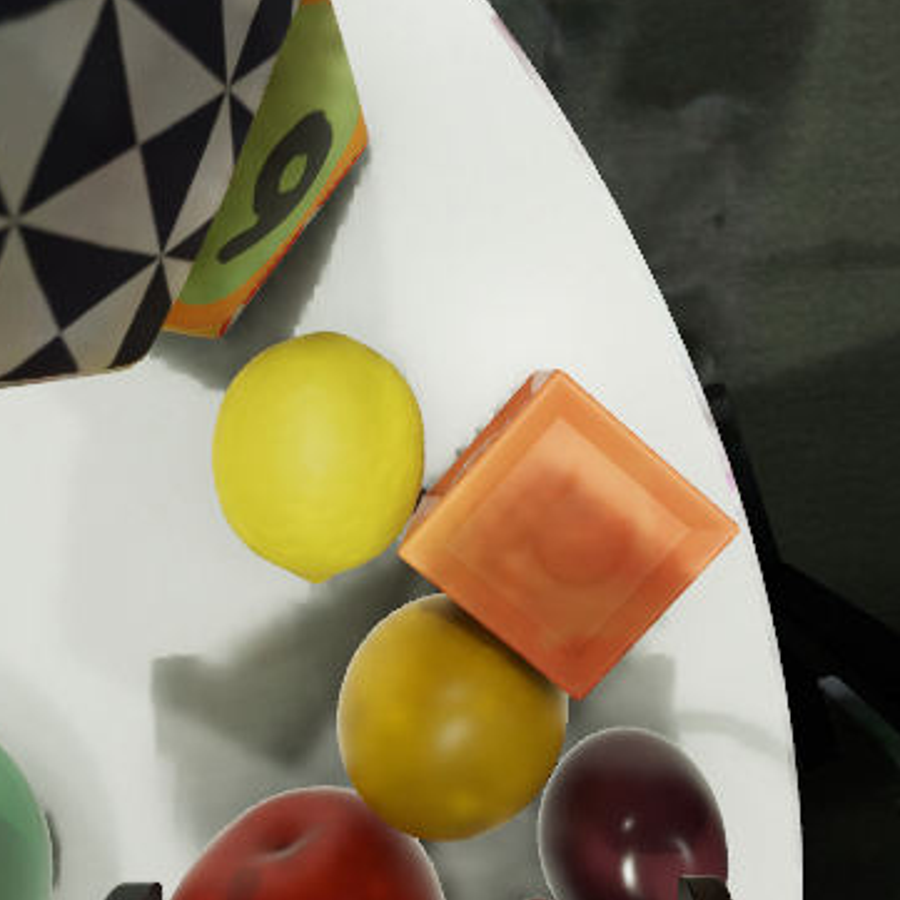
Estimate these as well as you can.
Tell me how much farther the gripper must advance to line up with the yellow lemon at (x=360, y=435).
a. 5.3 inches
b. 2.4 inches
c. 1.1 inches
c. 1.1 inches

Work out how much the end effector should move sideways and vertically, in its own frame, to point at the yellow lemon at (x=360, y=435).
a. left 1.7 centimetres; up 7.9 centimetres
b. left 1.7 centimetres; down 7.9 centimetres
a. left 1.7 centimetres; up 7.9 centimetres

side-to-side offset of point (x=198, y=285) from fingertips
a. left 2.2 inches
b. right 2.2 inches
a. left 2.2 inches

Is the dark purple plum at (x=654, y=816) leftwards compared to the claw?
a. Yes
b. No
b. No

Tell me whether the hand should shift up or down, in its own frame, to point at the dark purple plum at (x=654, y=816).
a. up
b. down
b. down

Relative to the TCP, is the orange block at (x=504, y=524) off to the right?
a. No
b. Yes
b. Yes

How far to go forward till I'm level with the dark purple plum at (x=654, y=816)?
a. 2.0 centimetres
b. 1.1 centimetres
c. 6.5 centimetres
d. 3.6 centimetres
d. 3.6 centimetres

